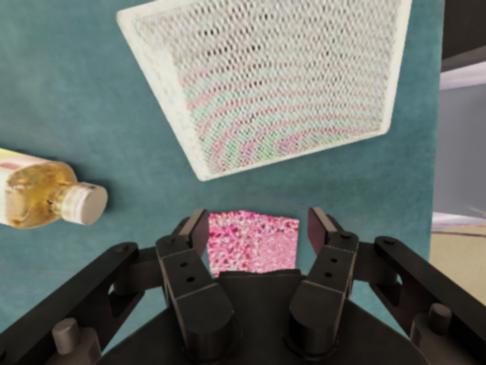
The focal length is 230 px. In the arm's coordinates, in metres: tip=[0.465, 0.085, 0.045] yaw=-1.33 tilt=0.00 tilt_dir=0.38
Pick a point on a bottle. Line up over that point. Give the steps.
Bottle: at (3, 172)
Spot straight below the gripper: (258, 177)
Offset right in the picture ≈ -0.226 m
Offset up in the picture ≈ 0.019 m
Picture right, in the arm's axes = (cos(yaw), sin(yaw)) = (cos(-1.33), sin(-1.33)) = (0.238, -0.971)
Picture up, in the arm's axes = (-sin(yaw), cos(yaw)) = (0.971, 0.238)
Move = offset right × picture right + offset up × picture up = -0.226 × (0.238, -0.971) + 0.019 × (0.971, 0.238) = (-0.035, 0.224) m
Target = tip + move = (0.465, 0.085) + (-0.035, 0.224) = (0.430, 0.309) m
Length of the move = √((-0.035)² + 0.224²) = 0.227 m
Lined up before moving (within 0.02 m)? 0.227 ≥ 0.02, so no
